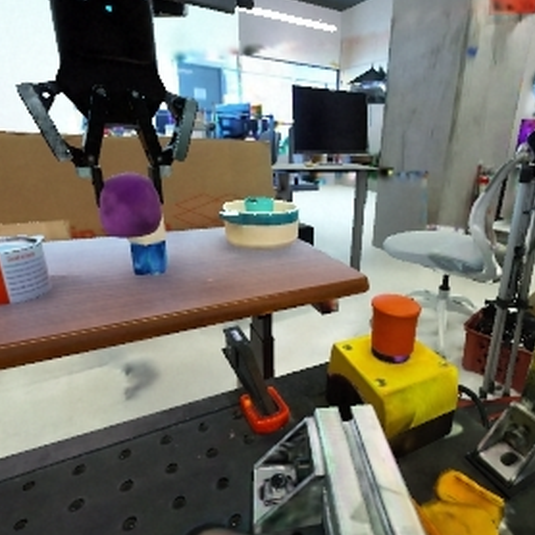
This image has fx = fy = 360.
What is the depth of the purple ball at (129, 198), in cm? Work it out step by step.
Physical size ≈ 6.0 cm
Opposite edges: (129, 173), (129, 238)
Apparent size = 238 - 173 = 65 px
Depth = focal length * physical size / apparent size = 360 * 6.0 / 65 = 33.2 cm
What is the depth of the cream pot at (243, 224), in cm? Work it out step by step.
Physical size ≈ 11.3 cm
Opposite edges: (225, 225), (298, 225)
Apparent size = 298 - 225 = 73 px
Depth = focal length * physical size / apparent size = 360 * 11.3 / 73 = 55.7 cm
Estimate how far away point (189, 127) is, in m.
0.346
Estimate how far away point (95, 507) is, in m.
0.202
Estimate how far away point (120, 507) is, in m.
0.202
